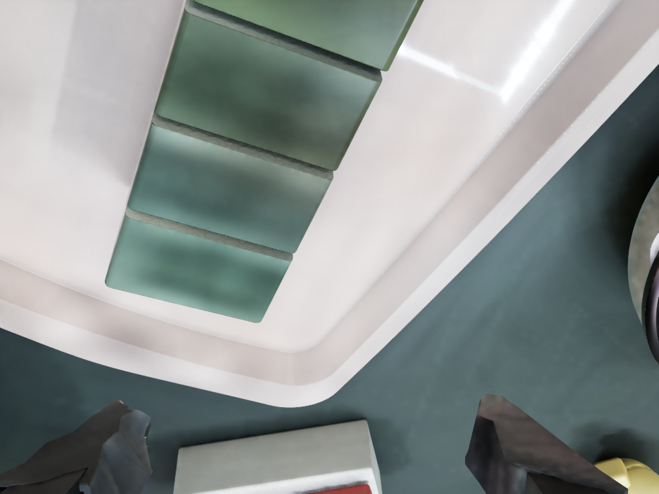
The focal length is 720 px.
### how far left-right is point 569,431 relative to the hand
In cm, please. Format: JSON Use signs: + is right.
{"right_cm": 9.7}

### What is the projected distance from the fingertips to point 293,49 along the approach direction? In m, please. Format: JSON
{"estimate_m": 0.012}

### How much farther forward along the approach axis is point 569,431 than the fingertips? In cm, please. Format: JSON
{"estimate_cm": 11.1}

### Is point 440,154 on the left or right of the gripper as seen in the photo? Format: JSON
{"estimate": "right"}

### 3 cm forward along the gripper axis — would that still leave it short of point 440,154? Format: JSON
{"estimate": true}

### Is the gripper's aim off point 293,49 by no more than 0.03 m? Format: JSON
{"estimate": false}

